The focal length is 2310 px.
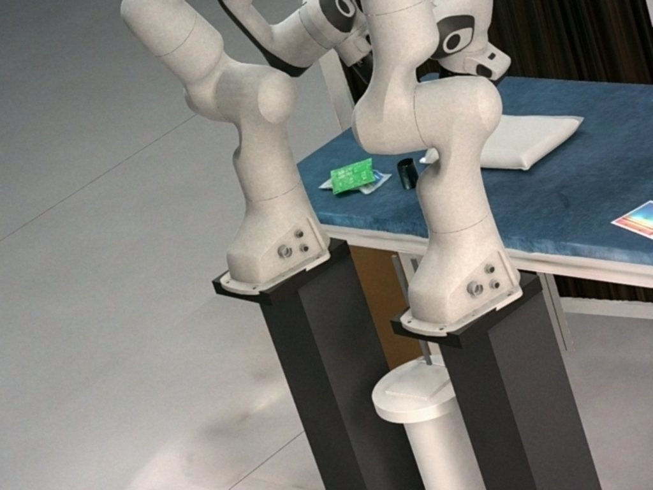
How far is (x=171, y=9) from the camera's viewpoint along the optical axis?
4.009 m

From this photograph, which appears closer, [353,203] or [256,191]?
[256,191]

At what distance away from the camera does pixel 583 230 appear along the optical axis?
4.080 metres

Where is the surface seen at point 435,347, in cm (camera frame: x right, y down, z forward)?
(23.3, 21.9, 494.0)

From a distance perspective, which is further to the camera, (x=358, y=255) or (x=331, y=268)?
(x=358, y=255)

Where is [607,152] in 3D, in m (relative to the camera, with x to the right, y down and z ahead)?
(0.530, -0.174, 4.350)

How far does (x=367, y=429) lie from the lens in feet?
14.446

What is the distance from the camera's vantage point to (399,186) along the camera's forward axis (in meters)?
4.509

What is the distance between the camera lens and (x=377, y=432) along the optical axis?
442.1cm

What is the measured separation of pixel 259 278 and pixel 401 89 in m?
0.602

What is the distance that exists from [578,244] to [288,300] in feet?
1.898

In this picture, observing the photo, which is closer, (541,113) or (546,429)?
(546,429)

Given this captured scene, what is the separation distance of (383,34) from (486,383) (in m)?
0.644

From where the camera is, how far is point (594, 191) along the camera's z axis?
13.825ft

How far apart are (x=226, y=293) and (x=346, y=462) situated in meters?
0.419

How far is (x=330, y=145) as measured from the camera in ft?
15.803

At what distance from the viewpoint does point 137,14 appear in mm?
3994

